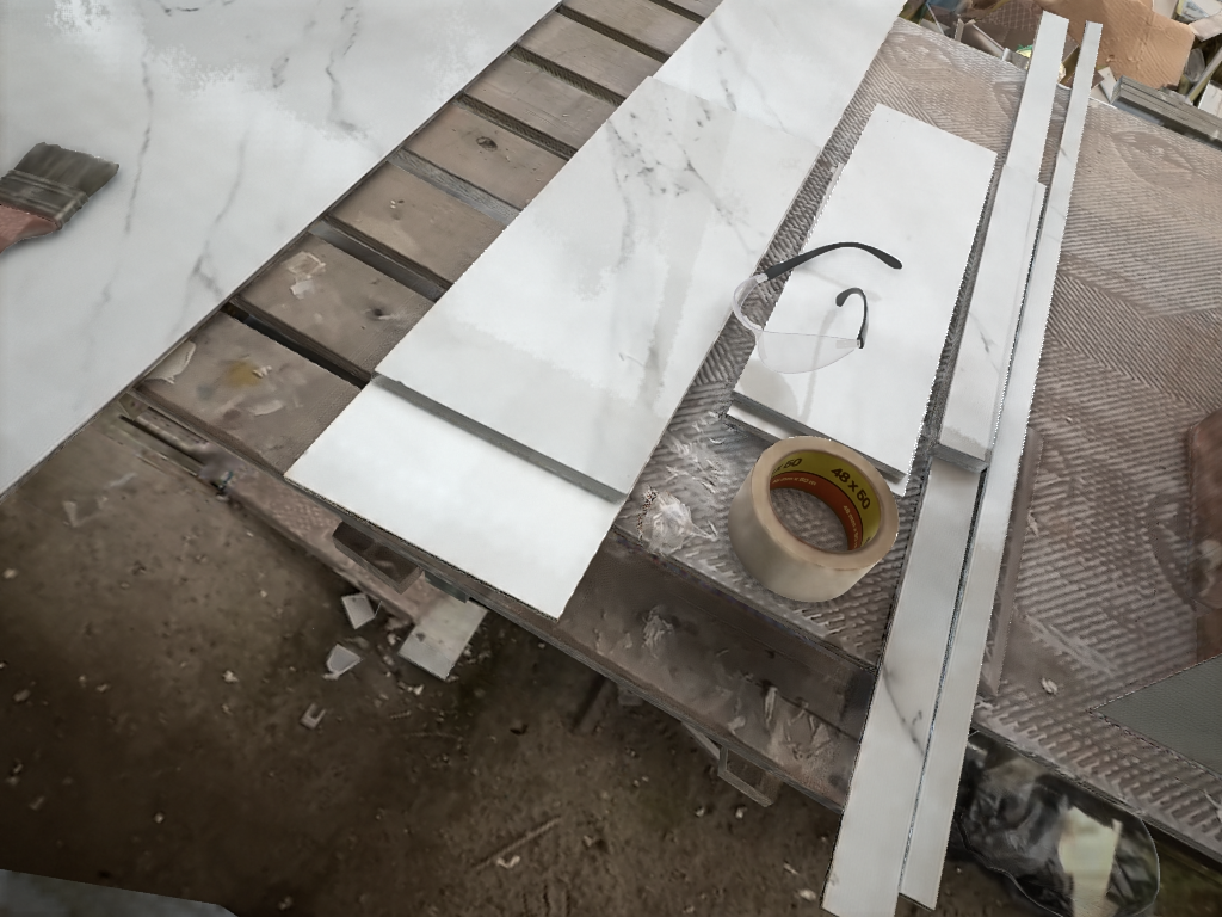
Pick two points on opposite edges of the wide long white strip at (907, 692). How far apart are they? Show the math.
Actual span ≈ 4.1 cm
Edges: (873, 684), (936, 699)
Apparent span = sqrt((936 - 873)^2 + (699 - 684)^2) = 65 px
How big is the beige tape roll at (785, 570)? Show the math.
Actual span ≈ 11.4 cm
Edges: (751, 576), (867, 461)
Apparent span = sqrt((867 - 751)^2 + (576 - 461)^2) = 163 px
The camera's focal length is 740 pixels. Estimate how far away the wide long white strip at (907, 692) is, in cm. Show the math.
Distance from the camera = focal length * actual span / apparent span = 740 * 4.1 / 65 = 46.7 cm
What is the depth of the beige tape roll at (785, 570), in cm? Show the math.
Distance from the camera = focal length * actual span / apparent span = 740 * 11.4 / 163 = 51.8 cm
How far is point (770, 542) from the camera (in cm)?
46.9
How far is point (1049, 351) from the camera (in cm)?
68.4
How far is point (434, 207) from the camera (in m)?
0.687
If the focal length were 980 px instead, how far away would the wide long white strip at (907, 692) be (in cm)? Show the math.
Distance from the camera = focal length * actual span / apparent span = 980 * 4.1 / 65 = 61.8 cm
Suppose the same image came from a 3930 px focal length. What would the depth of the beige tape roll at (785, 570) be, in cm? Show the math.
Distance from the camera = focal length * actual span / apparent span = 3930 * 11.4 / 163 = 274.9 cm
